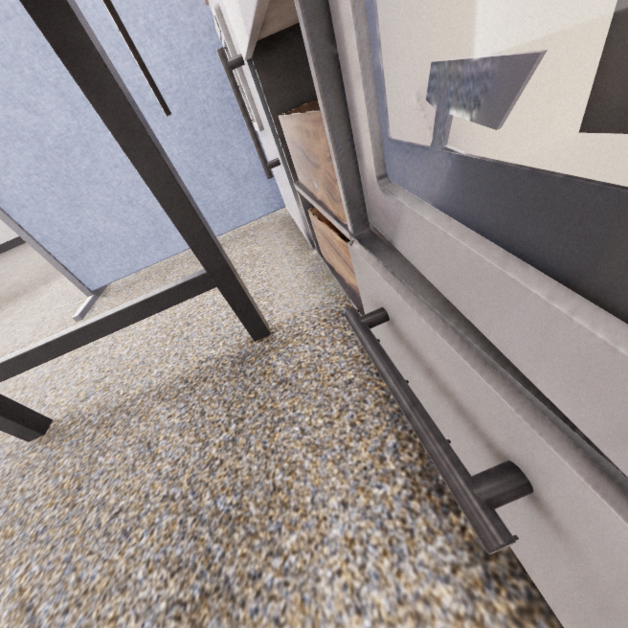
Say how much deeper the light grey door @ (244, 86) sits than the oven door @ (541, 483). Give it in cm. around 43.3 centimeters
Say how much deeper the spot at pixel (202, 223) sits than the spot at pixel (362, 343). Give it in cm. around 13.5 centimeters
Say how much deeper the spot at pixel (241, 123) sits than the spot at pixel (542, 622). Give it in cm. around 66.2 centimeters
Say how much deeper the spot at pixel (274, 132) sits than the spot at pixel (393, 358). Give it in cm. around 21.2 centimeters
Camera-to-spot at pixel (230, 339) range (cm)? around 53.6 centimeters
